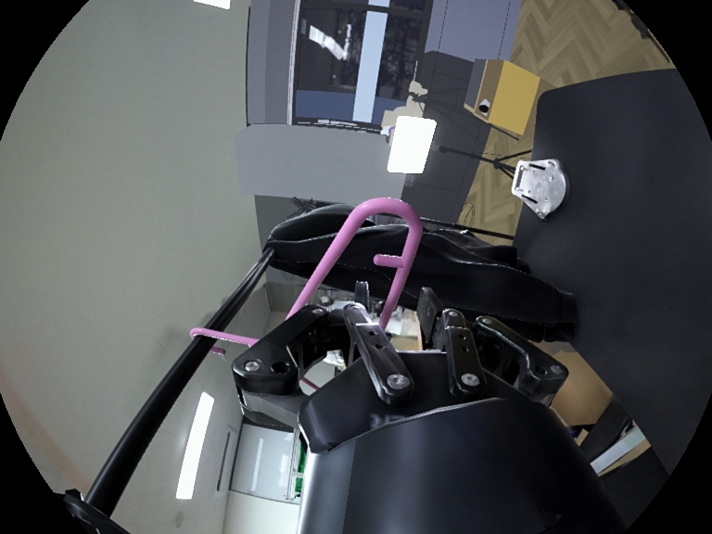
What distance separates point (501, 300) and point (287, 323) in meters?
0.505

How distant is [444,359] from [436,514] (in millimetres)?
78

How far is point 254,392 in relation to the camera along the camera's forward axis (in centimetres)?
7.7

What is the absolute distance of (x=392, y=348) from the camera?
92 millimetres

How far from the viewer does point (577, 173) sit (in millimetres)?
495

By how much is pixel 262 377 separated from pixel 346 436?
33 mm

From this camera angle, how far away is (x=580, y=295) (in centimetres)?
48.0

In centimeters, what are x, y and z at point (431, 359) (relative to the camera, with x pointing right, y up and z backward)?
(3.0, -3.7, -9.7)

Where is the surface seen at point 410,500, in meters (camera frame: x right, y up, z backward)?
(0.008, -0.035, -0.027)

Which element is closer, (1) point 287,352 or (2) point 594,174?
(1) point 287,352

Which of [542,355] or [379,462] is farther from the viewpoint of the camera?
[542,355]

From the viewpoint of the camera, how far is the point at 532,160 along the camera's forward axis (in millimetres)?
696

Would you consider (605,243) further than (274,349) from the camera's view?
Yes

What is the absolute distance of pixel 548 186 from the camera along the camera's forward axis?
1.975 feet

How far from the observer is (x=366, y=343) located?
0.093 m

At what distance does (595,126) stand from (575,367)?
0.719 metres

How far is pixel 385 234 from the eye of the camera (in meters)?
0.500
